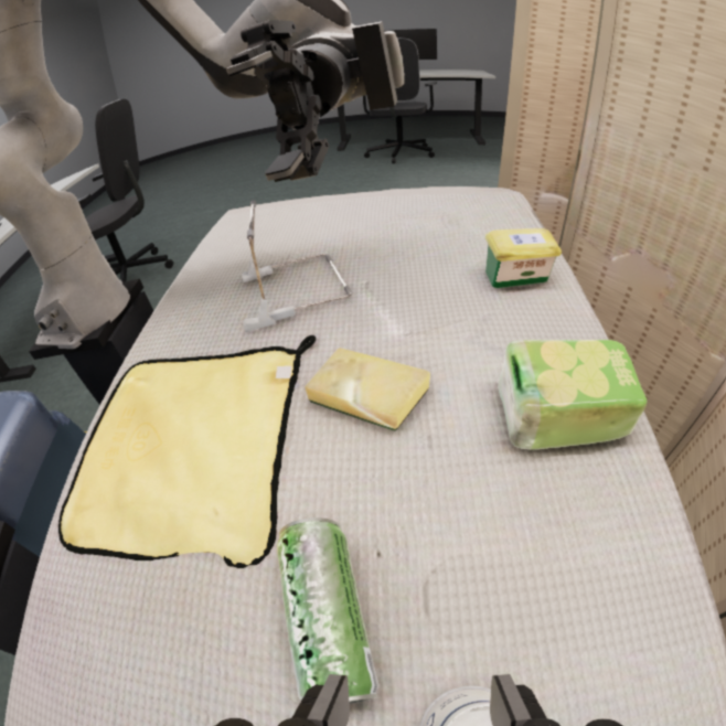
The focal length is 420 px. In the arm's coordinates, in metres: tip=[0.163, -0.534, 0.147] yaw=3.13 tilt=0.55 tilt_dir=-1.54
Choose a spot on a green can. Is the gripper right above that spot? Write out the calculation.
Green can: pixel (338, 619)
Where the gripper would land: (426, 700)
Error right in the picture ≈ -0.059 m
Error up in the picture ≈ 0.054 m
Picture right, in the arm's axes = (cos(yaw), sin(yaw)) = (cos(3.13), sin(3.13)) = (-1.000, 0.012)
Picture up, in the arm's axes = (-sin(yaw), cos(yaw)) = (-0.012, -1.000)
Move = error right · picture right + error up · picture up = -0.059 · (-1.000, 0.012) + 0.054 · (-0.012, -1.000) = (0.058, -0.055) m
Target = tip + move = (0.163, -0.534) + (0.058, -0.055) = (0.221, -0.589) m
Length of the move = √(0.058² + (-0.055)²) = 0.080 m
Lined up (within 0.02 m)? 0.080 ≥ 0.02, so no
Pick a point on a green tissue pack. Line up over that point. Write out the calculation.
Green tissue pack: pixel (598, 396)
Where the gripper would land: (426, 700)
Error right in the picture ≈ 0.160 m
Error up in the picture ≈ 0.241 m
Picture right, in the arm's axes = (cos(yaw), sin(yaw)) = (cos(3.13), sin(3.13)) = (-1.000, 0.012)
Picture up, in the arm's axes = (-sin(yaw), cos(yaw)) = (-0.012, -1.000)
Move = error right · picture right + error up · picture up = 0.160 · (-1.000, 0.012) + 0.241 · (-0.012, -1.000) = (-0.163, -0.239) m
Target = tip + move = (0.163, -0.534) + (-0.163, -0.239) = (0.000, -0.773) m
Length of the move = √((-0.163)² + (-0.239)²) = 0.289 m
Lined up before moving (within 0.02 m)? 0.289 ≥ 0.02, so no
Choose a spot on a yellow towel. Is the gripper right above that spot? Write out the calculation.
Yellow towel: pixel (183, 427)
Where the gripper would land: (426, 700)
Error right in the picture ≈ -0.277 m
Error up in the picture ≈ 0.258 m
Picture right, in the arm's axes = (cos(yaw), sin(yaw)) = (cos(3.13), sin(3.13)) = (-1.000, 0.012)
Picture up, in the arm's axes = (-sin(yaw), cos(yaw)) = (-0.012, -1.000)
Move = error right · picture right + error up · picture up = -0.277 · (-1.000, 0.012) + 0.258 · (-0.012, -1.000) = (0.274, -0.261) m
Target = tip + move = (0.163, -0.534) + (0.274, -0.261) = (0.437, -0.795) m
Length of the move = √(0.274² + (-0.261)²) = 0.378 m
Lined up (within 0.02 m)? 0.378 ≥ 0.02, so no
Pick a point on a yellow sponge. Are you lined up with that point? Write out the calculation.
Yellow sponge: pixel (353, 373)
Where the gripper would land: (426, 700)
Error right in the picture ≈ -0.075 m
Error up in the picture ≈ 0.311 m
Picture right, in the arm's axes = (cos(yaw), sin(yaw)) = (cos(3.13), sin(3.13)) = (-1.000, 0.012)
Picture up, in the arm's axes = (-sin(yaw), cos(yaw)) = (-0.012, -1.000)
Move = error right · picture right + error up · picture up = -0.075 · (-1.000, 0.012) + 0.311 · (-0.012, -1.000) = (0.071, -0.312) m
Target = tip + move = (0.163, -0.534) + (0.071, -0.312) = (0.234, -0.846) m
Length of the move = √(0.071² + (-0.312)²) = 0.320 m
Lined up (within 0.02 m)? 0.320 ≥ 0.02, so no
